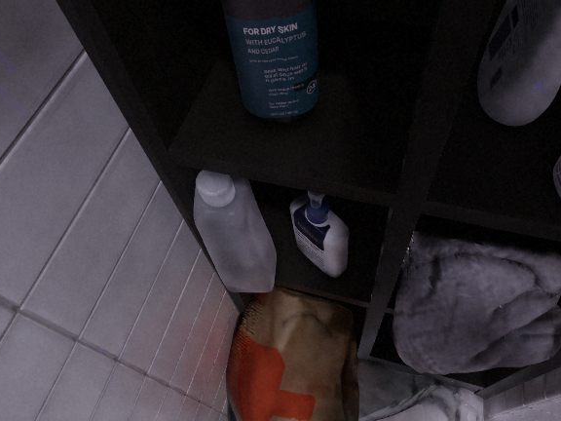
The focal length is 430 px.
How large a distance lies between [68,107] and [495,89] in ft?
0.986

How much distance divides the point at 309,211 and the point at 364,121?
0.126 metres

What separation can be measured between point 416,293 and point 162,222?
0.286 meters

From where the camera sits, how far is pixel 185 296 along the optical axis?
51.8 cm

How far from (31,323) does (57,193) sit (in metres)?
0.088

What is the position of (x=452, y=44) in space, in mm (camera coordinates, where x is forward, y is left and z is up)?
(198, -80, 77)

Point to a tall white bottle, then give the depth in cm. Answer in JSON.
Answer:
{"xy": [251, 260], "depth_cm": 45.1}

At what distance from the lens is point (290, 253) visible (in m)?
0.559

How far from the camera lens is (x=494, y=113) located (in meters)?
0.327

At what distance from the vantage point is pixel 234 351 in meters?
0.702

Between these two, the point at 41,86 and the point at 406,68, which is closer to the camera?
the point at 41,86

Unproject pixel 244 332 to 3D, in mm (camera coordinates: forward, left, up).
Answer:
(662, 55, -189)

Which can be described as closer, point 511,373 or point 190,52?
point 190,52

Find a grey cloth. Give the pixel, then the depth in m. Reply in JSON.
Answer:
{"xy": [460, 272], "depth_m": 0.445}

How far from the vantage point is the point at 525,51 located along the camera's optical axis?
28.1 centimetres

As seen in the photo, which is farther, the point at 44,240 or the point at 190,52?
the point at 190,52

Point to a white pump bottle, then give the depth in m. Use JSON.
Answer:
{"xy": [328, 259], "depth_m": 0.495}

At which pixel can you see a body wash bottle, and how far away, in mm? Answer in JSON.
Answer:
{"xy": [270, 33], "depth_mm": 278}

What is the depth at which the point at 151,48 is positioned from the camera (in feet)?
0.998

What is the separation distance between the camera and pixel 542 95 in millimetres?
288

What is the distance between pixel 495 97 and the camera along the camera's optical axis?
1.036 ft
